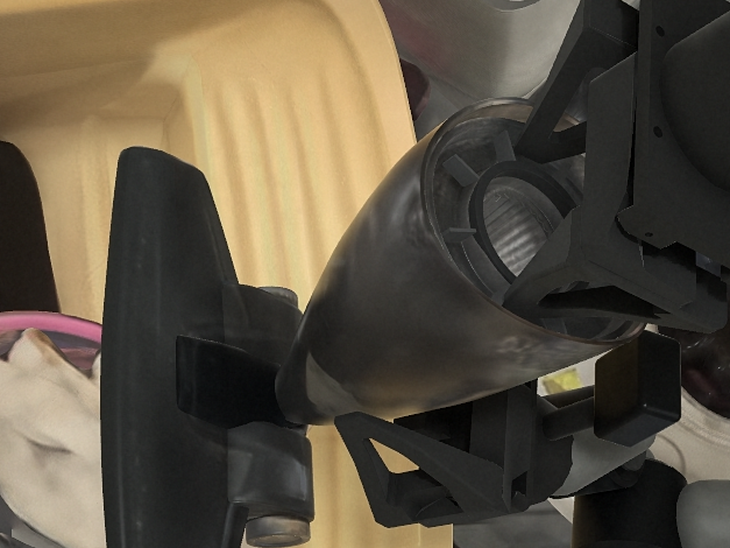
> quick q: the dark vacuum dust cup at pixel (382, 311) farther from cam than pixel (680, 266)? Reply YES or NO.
YES
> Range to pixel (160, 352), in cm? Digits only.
63.3
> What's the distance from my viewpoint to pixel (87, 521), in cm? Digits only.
82.3
